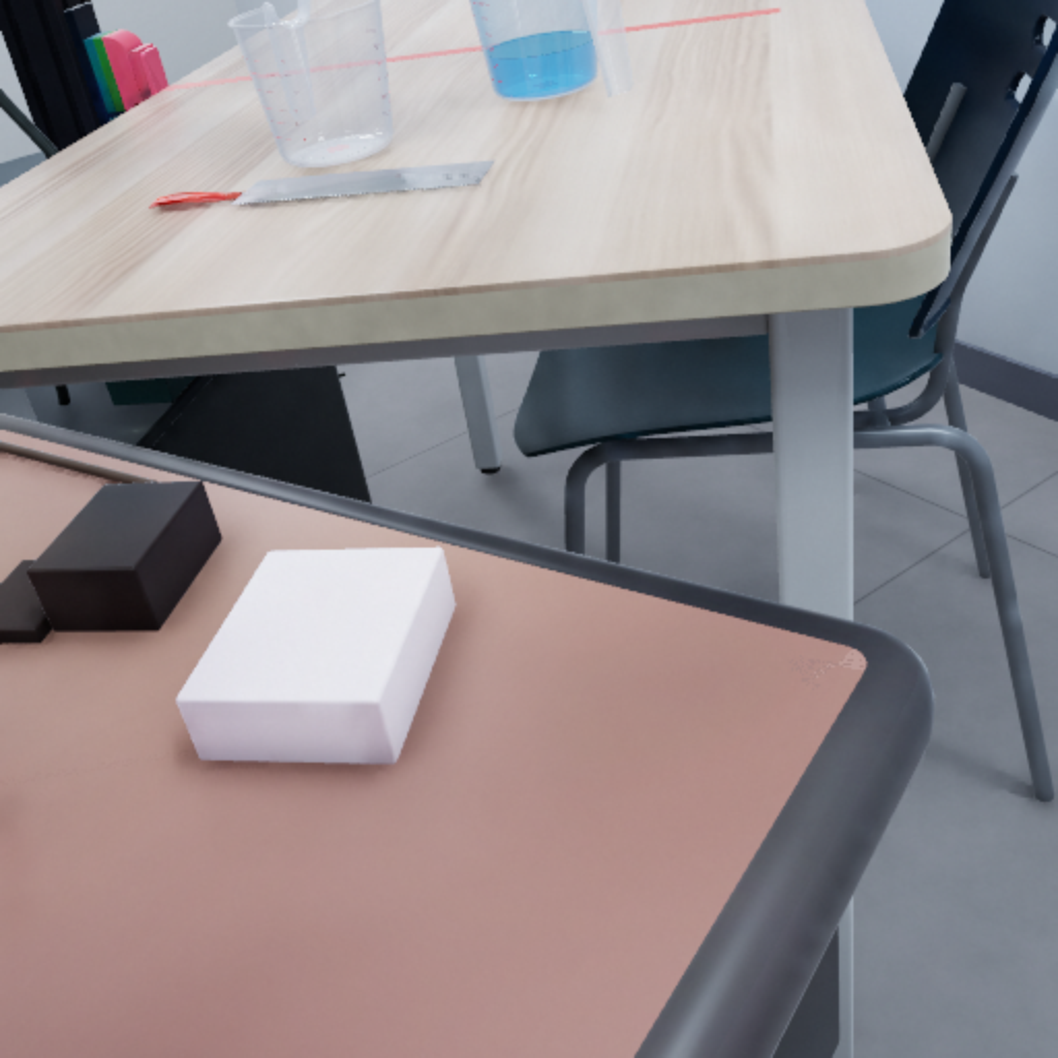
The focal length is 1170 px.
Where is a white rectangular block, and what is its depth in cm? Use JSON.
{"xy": [358, 614], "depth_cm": 26.1}
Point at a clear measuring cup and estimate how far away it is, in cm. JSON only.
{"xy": [325, 106], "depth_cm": 70.3}
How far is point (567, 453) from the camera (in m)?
1.922
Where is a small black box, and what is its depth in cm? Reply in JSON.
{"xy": [89, 563], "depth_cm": 29.4}
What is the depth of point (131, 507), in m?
0.315
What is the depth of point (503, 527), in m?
1.761
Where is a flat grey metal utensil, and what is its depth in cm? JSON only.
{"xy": [399, 176], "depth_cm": 68.0}
